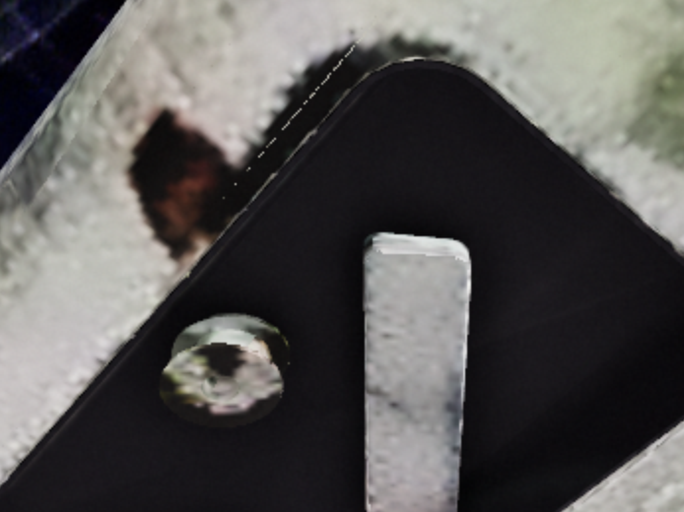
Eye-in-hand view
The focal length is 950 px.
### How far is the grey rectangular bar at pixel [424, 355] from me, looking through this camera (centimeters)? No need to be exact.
14 cm

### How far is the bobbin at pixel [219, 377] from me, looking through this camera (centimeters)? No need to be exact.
15 cm

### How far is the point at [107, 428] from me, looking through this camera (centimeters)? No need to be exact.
16 cm

